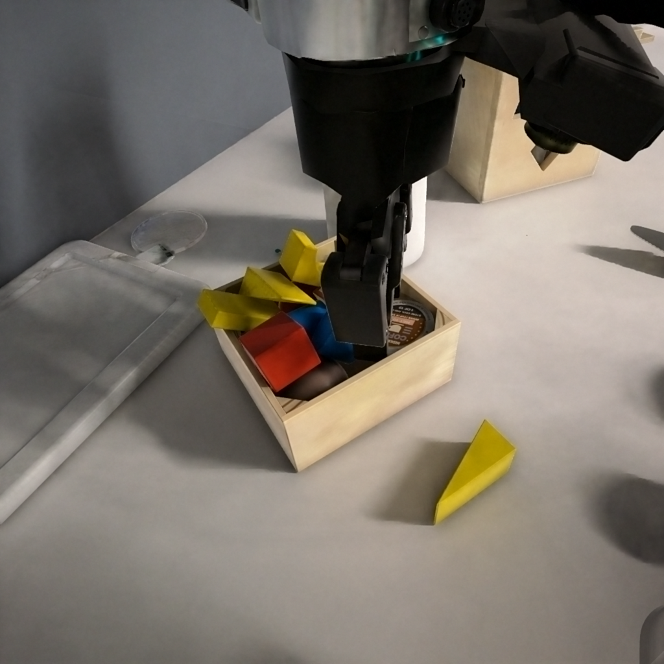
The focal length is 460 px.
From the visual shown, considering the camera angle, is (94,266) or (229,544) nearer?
(229,544)

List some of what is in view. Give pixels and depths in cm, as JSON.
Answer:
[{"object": "yellow bridge block", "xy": [300, 257], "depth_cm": 32.0}, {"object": "red block", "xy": [292, 358], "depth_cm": 27.2}, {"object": "tall yellow wedge", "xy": [476, 471], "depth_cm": 26.2}, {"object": "small wooden box", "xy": [386, 389], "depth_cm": 29.8}]

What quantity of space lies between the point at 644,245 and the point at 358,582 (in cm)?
39.2

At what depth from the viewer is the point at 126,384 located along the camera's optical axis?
35.3 centimetres

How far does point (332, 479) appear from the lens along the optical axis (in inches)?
11.70

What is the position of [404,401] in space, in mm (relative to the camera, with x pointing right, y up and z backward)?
(50, -49, -322)

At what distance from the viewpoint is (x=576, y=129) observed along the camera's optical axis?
0.142 meters

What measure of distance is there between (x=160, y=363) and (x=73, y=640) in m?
0.191

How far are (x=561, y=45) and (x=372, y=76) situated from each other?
61 millimetres

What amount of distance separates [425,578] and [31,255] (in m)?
0.461

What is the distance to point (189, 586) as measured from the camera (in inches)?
10.26

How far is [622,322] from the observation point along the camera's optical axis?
36.7 centimetres

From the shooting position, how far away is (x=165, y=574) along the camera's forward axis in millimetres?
266

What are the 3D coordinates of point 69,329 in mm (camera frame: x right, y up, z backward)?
(-226, 2, -398)

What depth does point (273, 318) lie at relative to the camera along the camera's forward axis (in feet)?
0.963

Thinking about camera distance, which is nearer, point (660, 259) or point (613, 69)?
point (613, 69)

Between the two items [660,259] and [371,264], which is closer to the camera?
[371,264]

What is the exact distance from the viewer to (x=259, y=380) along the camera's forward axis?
0.280m
